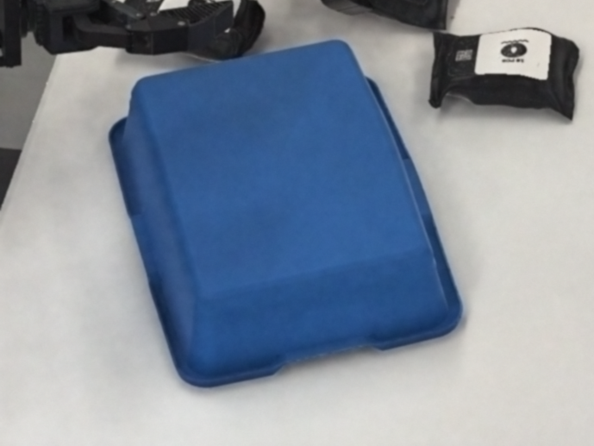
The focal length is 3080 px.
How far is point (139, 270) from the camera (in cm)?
254.4
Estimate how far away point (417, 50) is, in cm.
273.5
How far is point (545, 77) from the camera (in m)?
2.66
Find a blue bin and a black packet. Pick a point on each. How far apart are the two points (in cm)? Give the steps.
Blue bin: pixel (214, 192), depth: about 249.5 cm
Black packet: pixel (509, 76), depth: about 265.7 cm
Difference in the image plane: about 26.1 cm
Depth difference = 265.7 - 249.5 = 16.2 cm
Straight-line distance = sqrt(difference in the image plane^2 + depth difference^2) = sqrt(26.1^2 + 16.2^2) = 30.7 cm
